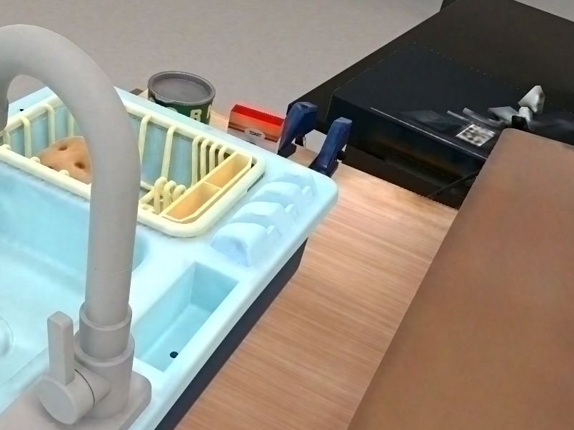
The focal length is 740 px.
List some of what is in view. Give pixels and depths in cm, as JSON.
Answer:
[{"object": "yellow dish rack", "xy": [184, 215], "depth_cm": 53.3}, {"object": "blue clamp", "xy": [336, 143], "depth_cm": 75.1}, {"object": "gray faucet", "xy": [93, 358], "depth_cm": 33.3}]

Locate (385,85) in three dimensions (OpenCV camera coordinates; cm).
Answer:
(14.3, -18.9, 109.0)

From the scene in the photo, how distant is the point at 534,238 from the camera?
55.7 centimetres

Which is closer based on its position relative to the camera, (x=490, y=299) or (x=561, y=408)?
(x=561, y=408)

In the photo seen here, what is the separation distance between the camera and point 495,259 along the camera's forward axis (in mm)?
524

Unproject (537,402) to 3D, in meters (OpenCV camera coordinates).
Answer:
(0.141, 0.105, 0.417)

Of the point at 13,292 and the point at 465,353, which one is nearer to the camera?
the point at 465,353

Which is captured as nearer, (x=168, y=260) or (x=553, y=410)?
(x=553, y=410)

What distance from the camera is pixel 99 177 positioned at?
281 mm

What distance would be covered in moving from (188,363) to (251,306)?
0.102 metres

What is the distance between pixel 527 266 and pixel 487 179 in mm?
112

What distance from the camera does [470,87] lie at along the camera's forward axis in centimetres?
114.7

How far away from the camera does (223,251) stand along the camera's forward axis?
487mm

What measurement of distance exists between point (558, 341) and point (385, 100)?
630mm

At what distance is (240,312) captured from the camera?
0.456 metres

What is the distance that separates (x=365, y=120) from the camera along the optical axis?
1.019 metres

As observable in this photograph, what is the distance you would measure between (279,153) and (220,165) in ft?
0.654

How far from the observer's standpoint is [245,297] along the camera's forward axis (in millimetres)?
459
